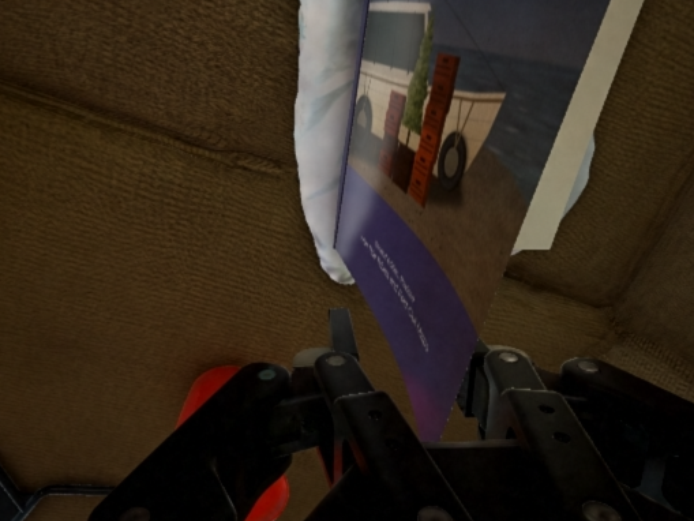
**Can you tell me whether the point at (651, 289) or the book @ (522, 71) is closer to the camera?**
the book @ (522, 71)

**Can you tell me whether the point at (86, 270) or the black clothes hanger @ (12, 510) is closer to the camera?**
the point at (86, 270)

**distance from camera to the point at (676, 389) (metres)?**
0.33 m

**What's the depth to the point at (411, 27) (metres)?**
0.17 m

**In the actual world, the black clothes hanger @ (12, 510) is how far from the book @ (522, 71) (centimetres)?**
45 cm

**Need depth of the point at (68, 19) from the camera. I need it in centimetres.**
22 cm

